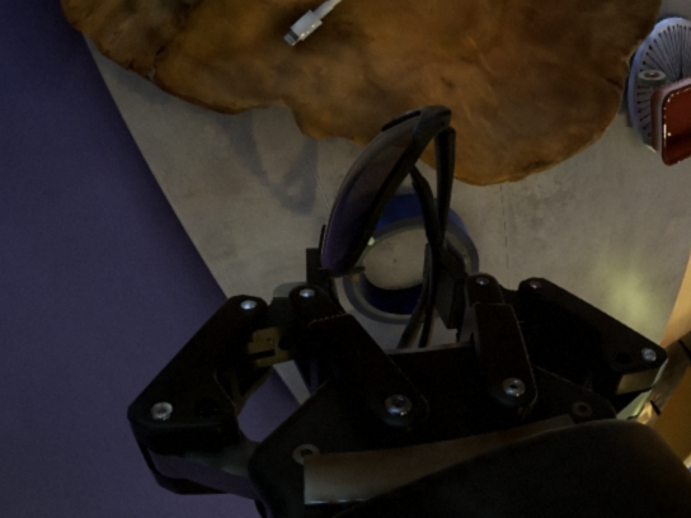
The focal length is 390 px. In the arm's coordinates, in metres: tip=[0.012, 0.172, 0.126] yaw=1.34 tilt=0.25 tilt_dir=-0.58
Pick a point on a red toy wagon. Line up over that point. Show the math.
Red toy wagon: pixel (678, 107)
Going straight down, the gripper lands at: (361, 175)
Offset right in the image ≈ 0.209 m
Offset up in the image ≈ 0.075 m
Image right, in the arm's axes = (cos(yaw), sin(yaw)) = (cos(1.34), sin(1.34)) = (0.229, 0.973)
Image up, in the arm's axes = (-sin(yaw), cos(yaw)) = (-0.973, 0.229)
Move = offset right × image right + offset up × image up = 0.209 × (0.229, 0.973) + 0.075 × (-0.973, 0.229) = (-0.025, 0.221) m
Target = tip + move = (0.012, 0.172) + (-0.025, 0.221) = (-0.013, 0.393) m
Length of the move = √((-0.025)² + 0.221²) = 0.222 m
Lined up before the move (within 0.02 m)? 0.222 ≥ 0.02, so no
